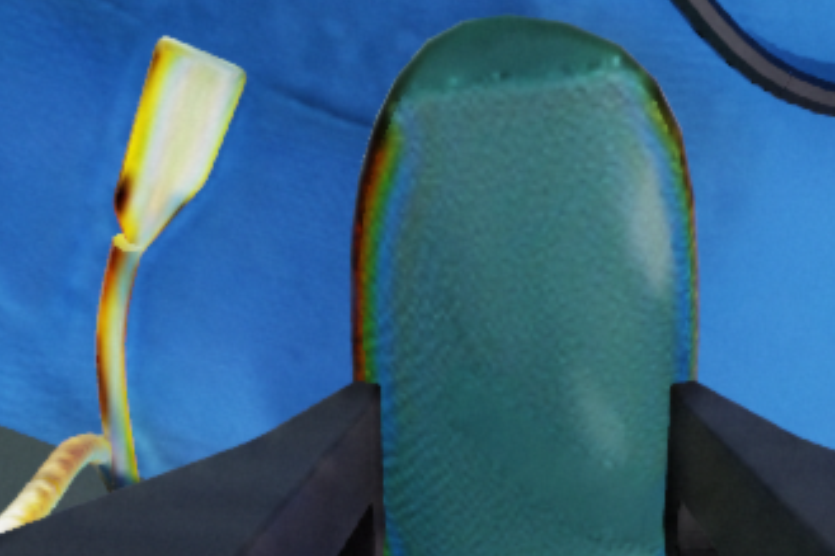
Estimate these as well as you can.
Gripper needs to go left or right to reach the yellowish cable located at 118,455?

Left.

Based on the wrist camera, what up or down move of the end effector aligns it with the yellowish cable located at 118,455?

Just 1.9 centimetres down.

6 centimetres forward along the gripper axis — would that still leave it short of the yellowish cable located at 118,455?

no

